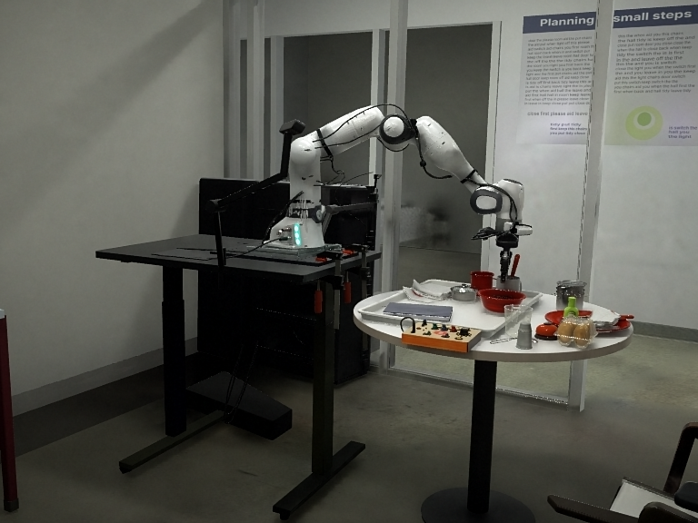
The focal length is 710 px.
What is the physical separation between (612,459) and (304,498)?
4.480 ft

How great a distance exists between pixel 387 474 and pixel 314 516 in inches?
16.90

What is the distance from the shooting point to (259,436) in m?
3.17

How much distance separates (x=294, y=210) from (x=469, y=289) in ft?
2.24

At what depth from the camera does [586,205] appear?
3.38 metres

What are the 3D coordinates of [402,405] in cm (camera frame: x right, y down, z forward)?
(26.6, 72.2, 358.2)

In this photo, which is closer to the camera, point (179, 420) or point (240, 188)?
point (179, 420)

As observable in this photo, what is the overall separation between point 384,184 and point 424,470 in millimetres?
1628

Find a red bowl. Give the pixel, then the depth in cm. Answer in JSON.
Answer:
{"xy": [485, 294], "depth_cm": 247.3}

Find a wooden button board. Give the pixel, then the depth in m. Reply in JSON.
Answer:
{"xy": [439, 333], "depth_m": 2.026}

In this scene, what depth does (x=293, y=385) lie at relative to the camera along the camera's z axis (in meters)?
3.84

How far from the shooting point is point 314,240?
2546 mm

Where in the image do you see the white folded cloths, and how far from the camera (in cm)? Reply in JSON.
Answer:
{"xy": [438, 291], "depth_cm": 262.5}

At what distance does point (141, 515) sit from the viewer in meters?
2.48

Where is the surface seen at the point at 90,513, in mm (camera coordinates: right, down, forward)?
(-900, 878, 2488)

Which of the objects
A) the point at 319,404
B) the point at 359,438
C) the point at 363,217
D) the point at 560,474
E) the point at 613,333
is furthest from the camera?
the point at 363,217

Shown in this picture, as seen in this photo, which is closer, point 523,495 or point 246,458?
point 523,495

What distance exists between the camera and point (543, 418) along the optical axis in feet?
11.34

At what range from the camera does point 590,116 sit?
3.31 m

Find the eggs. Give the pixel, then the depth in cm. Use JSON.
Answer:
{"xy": [575, 325], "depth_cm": 200.7}

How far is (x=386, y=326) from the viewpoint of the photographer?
2.21 m
